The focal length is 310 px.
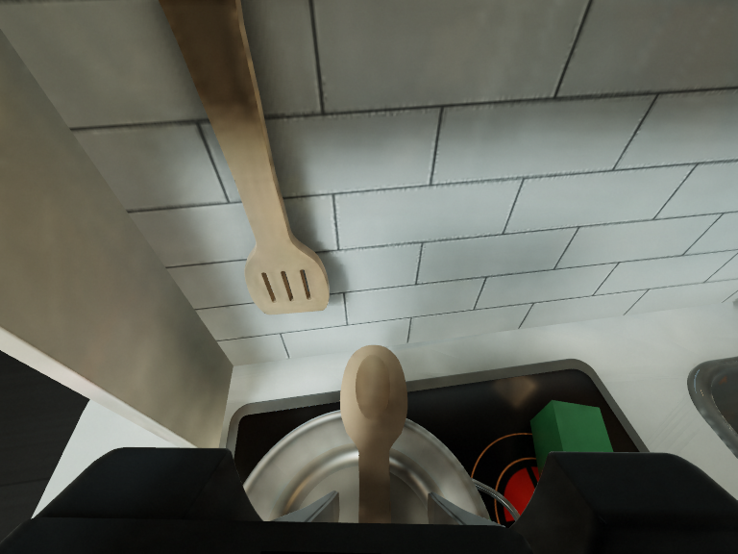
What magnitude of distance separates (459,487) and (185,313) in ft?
0.59

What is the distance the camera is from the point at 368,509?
151 millimetres

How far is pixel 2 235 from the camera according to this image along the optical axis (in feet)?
0.30

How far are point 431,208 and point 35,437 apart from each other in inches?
43.32

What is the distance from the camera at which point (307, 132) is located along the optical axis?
131 millimetres

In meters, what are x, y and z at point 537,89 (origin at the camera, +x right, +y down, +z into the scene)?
(0.071, -0.078, 0.130)

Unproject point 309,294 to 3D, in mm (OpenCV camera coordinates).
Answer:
(-34, 10, 177)

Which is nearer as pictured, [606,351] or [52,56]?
[52,56]

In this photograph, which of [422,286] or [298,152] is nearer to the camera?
[298,152]

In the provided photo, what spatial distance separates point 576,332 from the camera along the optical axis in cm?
26.9

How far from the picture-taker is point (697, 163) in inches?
6.60

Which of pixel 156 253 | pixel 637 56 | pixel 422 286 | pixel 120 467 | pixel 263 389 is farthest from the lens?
pixel 263 389

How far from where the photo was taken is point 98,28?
0.328 feet

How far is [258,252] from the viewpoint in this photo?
0.15 meters

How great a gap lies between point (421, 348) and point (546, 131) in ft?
0.58

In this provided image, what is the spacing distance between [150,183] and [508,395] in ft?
0.84

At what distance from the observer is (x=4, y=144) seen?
9.4cm
